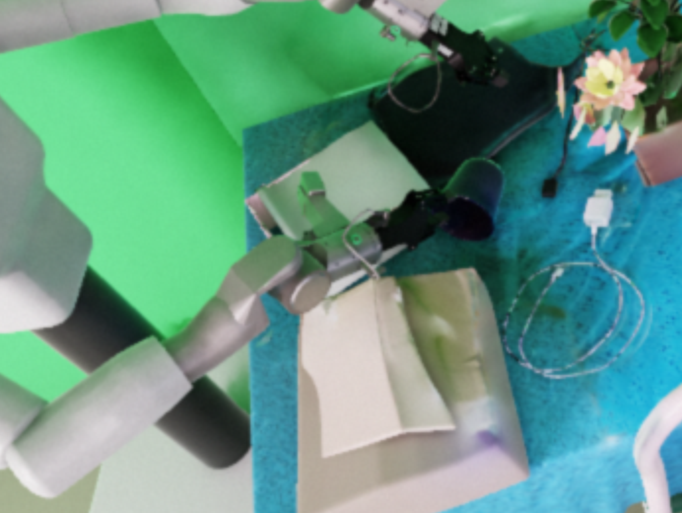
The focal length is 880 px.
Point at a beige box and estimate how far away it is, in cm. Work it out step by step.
Position in the image: (407, 450)
Edge pixels: (298, 424), (508, 375)
Apparent size = √((508 − 298)² + (424 − 375)²) = 216 px
Actual size ≈ 27.7 cm
Depth = focal length × actual size / apparent size = 880 × 27.7 / 216 = 112.9 cm
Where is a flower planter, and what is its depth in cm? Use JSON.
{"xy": [677, 123], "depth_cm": 117.5}
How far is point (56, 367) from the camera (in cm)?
213.9
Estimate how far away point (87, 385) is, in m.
0.955
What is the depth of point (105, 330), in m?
1.376
